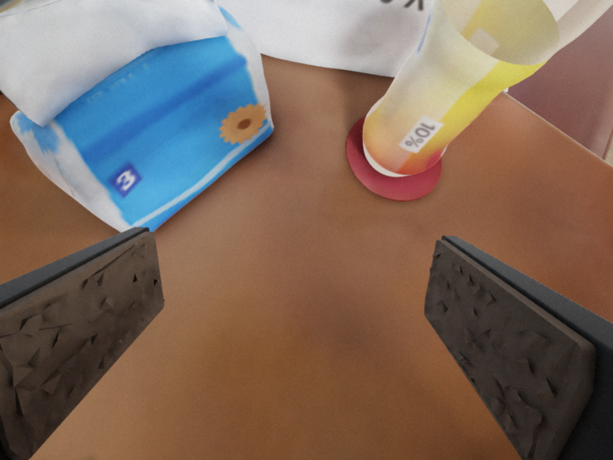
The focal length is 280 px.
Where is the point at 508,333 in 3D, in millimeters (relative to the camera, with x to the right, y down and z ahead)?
(36, 19, 50)

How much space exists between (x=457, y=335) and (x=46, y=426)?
83 mm

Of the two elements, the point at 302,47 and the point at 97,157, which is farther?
the point at 302,47

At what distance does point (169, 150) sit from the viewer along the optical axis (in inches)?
7.00

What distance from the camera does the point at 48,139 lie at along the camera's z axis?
13.2cm

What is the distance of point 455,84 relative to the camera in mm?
151

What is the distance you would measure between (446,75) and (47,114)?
7.76 inches

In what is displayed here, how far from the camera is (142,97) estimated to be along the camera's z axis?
0.15 metres

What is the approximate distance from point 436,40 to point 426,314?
0.452 feet

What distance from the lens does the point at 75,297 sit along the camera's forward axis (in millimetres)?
53

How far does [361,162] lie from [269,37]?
0.14 m

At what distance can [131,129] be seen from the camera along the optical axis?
15.2 cm

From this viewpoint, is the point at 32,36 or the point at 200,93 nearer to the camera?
the point at 32,36

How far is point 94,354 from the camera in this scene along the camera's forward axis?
0.06 m

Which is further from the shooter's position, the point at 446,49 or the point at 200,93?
the point at 200,93

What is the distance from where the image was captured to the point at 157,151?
0.17 metres

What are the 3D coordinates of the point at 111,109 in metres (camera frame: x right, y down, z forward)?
(-0.100, -0.062, 0.145)
